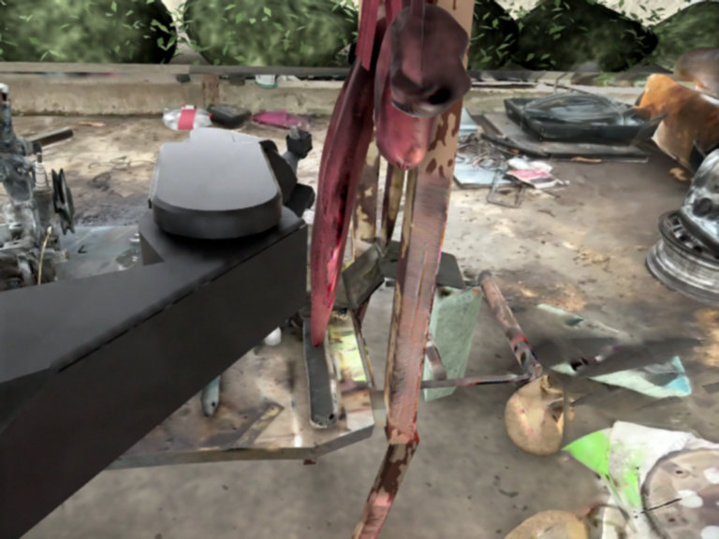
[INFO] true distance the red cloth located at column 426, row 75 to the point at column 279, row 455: 17.0 in
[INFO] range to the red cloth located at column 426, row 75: 15.6 in
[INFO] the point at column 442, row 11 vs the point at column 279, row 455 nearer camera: the point at column 442, row 11
